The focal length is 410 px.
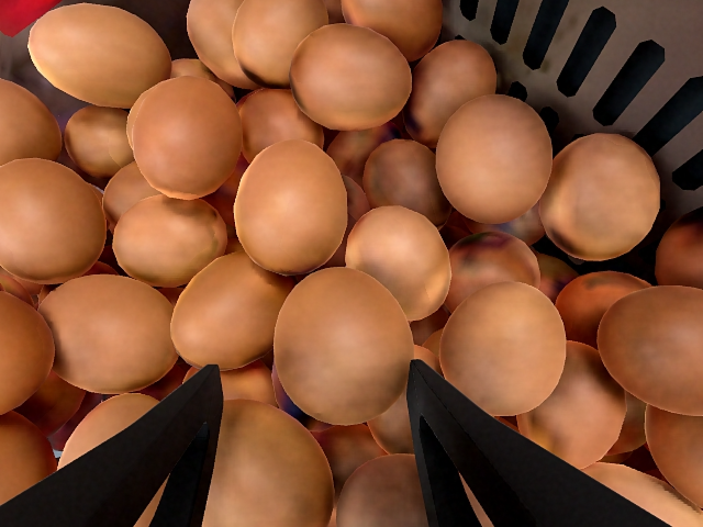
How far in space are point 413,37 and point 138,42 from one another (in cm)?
11.9

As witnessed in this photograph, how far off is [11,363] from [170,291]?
89 mm

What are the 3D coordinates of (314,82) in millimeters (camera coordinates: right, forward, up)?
(-14, 150, 66)

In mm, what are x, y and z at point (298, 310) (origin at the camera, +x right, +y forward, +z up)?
(-15, 115, -13)

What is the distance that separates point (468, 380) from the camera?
4.82 inches

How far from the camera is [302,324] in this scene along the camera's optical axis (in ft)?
0.366

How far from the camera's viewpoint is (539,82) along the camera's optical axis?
0.171 metres

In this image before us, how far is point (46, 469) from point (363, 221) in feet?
0.450

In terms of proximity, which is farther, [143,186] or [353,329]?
[143,186]

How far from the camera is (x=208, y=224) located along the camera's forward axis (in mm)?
168

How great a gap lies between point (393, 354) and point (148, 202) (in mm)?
121

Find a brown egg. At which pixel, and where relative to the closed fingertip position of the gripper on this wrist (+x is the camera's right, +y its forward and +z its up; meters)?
(325,342), offset (0.003, -0.006, 0.011)

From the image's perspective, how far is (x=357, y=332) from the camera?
0.108 metres

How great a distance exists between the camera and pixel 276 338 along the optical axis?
119 mm

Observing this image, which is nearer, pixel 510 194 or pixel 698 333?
pixel 698 333

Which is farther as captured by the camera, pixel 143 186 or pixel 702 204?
pixel 143 186

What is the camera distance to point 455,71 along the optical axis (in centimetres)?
16.4

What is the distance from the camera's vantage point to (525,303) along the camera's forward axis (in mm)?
120
